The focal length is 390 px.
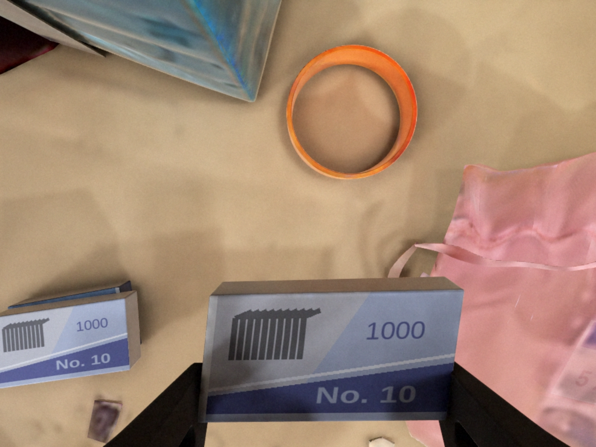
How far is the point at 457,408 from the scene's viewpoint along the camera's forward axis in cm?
8.9

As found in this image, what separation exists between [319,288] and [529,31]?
17.3 cm

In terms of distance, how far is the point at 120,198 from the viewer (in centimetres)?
19.0

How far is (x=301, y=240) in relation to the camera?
19.2cm

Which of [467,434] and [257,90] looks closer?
[467,434]

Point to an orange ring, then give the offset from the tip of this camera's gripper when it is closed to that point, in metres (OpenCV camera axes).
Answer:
(407, 127), offset (0.042, -0.083, 0.067)

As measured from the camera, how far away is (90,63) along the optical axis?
18.3cm

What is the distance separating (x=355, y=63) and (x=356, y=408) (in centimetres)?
14.8

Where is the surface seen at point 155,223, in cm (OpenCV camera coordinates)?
(-7.0, 0.0, 19.1)

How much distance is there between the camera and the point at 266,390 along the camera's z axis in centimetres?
9.4

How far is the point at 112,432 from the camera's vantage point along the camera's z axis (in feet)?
0.658

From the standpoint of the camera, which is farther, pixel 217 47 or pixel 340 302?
pixel 217 47

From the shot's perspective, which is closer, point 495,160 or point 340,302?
point 340,302

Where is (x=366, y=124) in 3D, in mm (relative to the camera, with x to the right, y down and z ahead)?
(33, -48, 187)

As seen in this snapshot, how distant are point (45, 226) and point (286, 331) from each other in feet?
0.520

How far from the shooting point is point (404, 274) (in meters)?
0.194

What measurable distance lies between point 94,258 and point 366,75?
15.9 centimetres

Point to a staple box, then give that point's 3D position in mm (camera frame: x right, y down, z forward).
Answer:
[341, 357], at (10, 32, 92)

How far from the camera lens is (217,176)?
189mm
